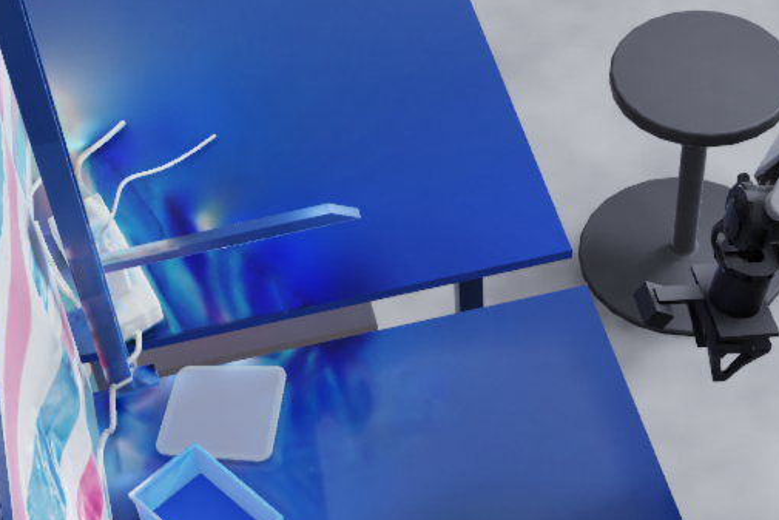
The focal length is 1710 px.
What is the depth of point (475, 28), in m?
2.362
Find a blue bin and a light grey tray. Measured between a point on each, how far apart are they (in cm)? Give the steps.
Blue bin: at (216, 503), depth ≈ 187.7 cm
Light grey tray: at (232, 403), depth ≈ 196.0 cm
Difference across the image ≈ 10.8 cm
Depth difference = 196.0 - 187.7 = 8.3 cm
Total distance = √(difference across the image² + depth difference²) = √(10.8² + 8.3²) = 13.6 cm
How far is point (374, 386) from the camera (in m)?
1.976
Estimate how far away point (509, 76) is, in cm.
340.2
